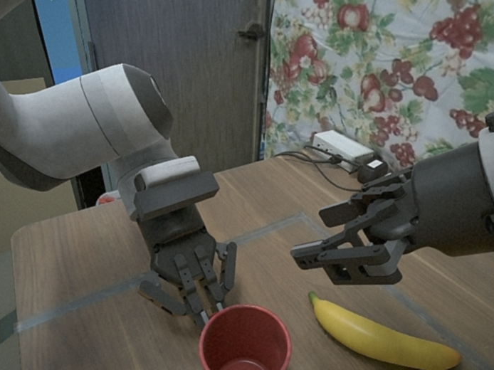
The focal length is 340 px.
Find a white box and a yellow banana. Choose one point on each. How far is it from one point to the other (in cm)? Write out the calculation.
White box: at (332, 146), depth ~ 83.7 cm
Yellow banana: at (375, 338), depth ~ 40.7 cm
Difference in the image plane ~ 25.2 cm
Depth difference = 83.7 - 40.7 = 43.0 cm
Distance = sqrt(difference in the image plane**2 + depth difference**2) = sqrt(25.2**2 + 43.0**2) = 49.8 cm
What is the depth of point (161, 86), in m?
1.845
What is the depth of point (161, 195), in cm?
37.0
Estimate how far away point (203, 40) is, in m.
1.865
